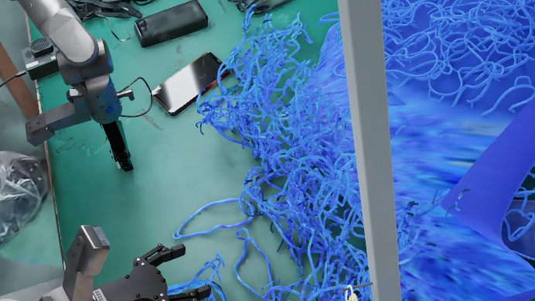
Find the distance between the black power bank located at column 174, row 23 and the camera. In centimetres, please. Approximately 198 centimetres.
how long is the thing, the black power bank located at column 174, row 23
In centimetres, please. Approximately 15 centimetres.
